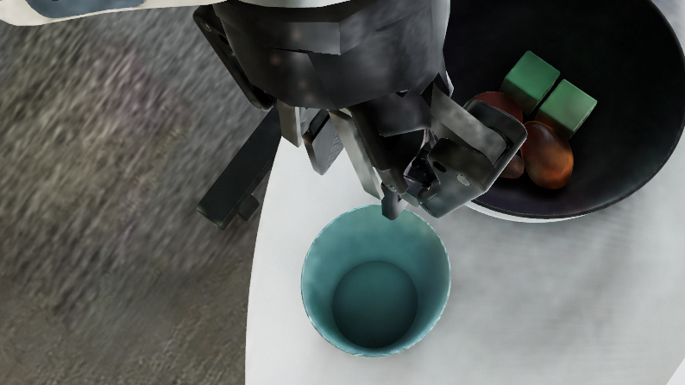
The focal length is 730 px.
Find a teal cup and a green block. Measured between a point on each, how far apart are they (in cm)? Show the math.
Teal cup: pixel (384, 262), depth: about 45.7 cm
Green block: pixel (537, 72), depth: about 45.7 cm
Difference across the image: about 15.4 cm
Depth difference = 45.7 - 45.7 = 0.0 cm
Distance = sqrt(difference across the image^2 + depth difference^2) = sqrt(15.4^2 + 0.0^2) = 15.4 cm
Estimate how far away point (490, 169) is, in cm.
24.3
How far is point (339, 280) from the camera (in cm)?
45.5
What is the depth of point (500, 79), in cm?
48.6
